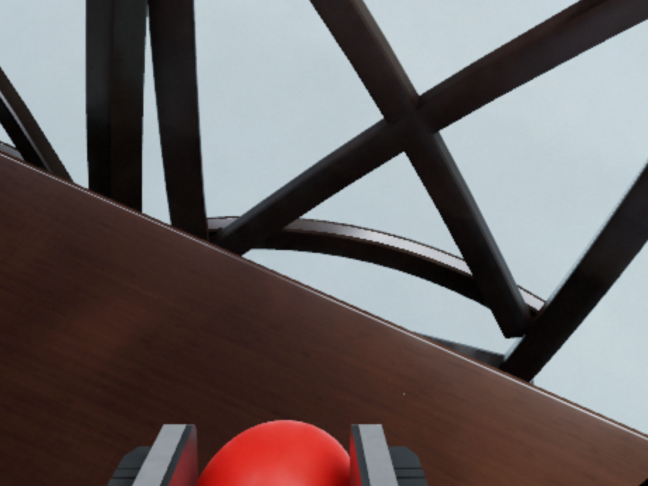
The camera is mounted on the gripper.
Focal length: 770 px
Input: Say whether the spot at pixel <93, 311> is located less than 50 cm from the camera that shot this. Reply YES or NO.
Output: YES
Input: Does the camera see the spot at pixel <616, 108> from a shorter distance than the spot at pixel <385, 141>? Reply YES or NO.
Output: NO
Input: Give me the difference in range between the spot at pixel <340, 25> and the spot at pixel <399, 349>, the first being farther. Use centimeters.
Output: About 15 cm further away.
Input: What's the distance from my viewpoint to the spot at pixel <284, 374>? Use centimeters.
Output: Looks like 35 cm.
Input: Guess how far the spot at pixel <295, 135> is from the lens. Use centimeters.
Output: 140 cm.
